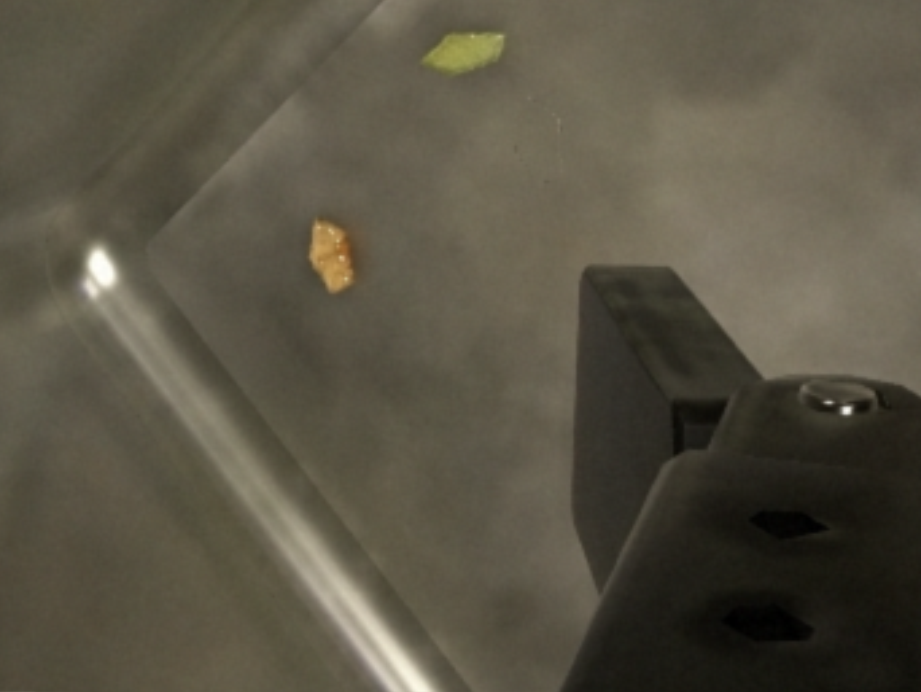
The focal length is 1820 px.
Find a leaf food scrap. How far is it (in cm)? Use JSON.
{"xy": [469, 49], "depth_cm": 42.9}
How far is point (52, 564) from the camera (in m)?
0.440
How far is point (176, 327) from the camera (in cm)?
49.7
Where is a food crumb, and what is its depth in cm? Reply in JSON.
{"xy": [327, 265], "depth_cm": 46.4}
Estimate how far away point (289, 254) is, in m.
0.473
